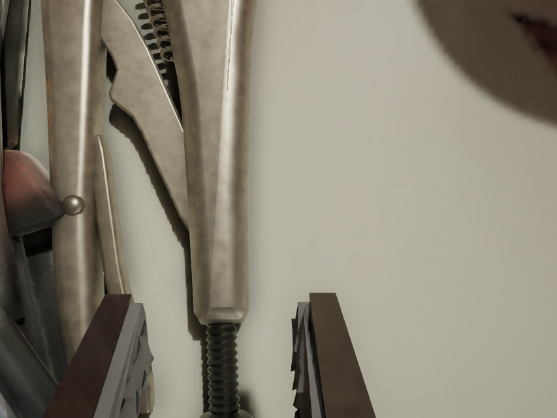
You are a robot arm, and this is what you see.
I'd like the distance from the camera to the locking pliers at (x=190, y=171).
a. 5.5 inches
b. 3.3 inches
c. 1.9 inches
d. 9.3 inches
a
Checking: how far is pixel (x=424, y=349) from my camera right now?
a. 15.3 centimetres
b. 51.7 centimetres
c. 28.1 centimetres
a
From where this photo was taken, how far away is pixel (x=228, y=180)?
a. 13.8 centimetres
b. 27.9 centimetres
a
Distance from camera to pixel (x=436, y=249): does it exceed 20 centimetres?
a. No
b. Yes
a
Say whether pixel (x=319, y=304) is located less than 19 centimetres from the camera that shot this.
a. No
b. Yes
b
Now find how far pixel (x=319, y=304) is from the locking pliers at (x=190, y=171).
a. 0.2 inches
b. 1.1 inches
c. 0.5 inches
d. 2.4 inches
d
